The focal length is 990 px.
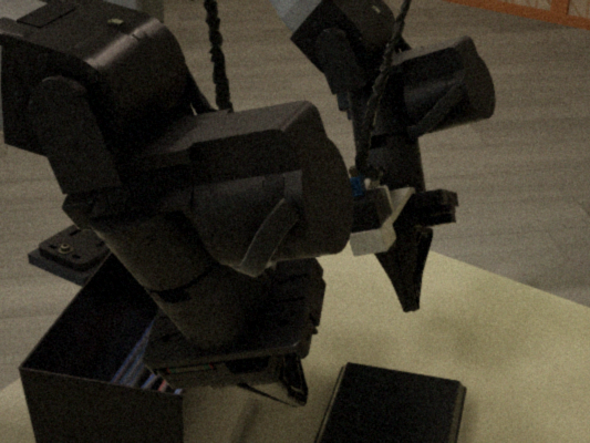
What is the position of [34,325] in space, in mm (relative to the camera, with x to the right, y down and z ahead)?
(-586, 233, 2229)

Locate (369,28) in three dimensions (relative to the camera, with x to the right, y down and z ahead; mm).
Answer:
(63, -165, 842)

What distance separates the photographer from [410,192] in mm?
841

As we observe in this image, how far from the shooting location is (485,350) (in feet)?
3.103

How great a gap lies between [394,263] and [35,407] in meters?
0.334

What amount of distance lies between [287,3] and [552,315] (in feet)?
1.362

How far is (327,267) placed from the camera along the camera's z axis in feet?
3.518

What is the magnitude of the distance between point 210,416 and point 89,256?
0.368 metres

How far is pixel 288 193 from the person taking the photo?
445 millimetres

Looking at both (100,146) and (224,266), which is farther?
(224,266)

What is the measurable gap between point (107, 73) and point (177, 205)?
0.227ft

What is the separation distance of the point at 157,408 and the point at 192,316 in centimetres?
14.7

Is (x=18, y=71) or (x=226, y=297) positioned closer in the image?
(x=18, y=71)

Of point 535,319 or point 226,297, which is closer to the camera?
point 226,297

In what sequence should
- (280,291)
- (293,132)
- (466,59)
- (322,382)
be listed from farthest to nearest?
1. (322,382)
2. (466,59)
3. (280,291)
4. (293,132)

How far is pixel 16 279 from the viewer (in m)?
2.389

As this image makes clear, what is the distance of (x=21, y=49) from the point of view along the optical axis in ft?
1.476

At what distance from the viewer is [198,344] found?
548 millimetres

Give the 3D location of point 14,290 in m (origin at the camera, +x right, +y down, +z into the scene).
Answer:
(-0.664, 0.164, 2.348)

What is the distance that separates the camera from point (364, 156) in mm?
768

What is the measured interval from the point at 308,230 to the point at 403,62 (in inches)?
16.61

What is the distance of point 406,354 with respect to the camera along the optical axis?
0.939 metres

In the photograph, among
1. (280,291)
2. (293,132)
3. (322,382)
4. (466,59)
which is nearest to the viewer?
(293,132)
